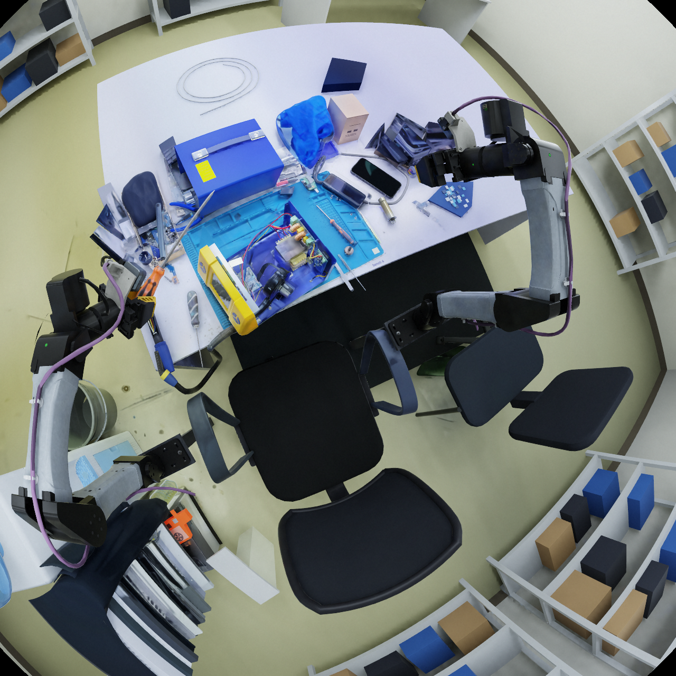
The camera is separated from the blue black cable connector at <164, 373> by 25.3 inches.
Checking the large orange screwdriver at <159, 273> against the blue metal cover at <225, 156>, the farther from the camera turns out to be the blue metal cover.
The estimated depth of the blue plastic bag at <303, 129> from the camera is 30.1 inches.
Seen from the camera, the beige carton at <339, 112> lies at a depth of 29.0 inches.
From the lens, the black chair at <328, 548> is about 27.3 inches away.
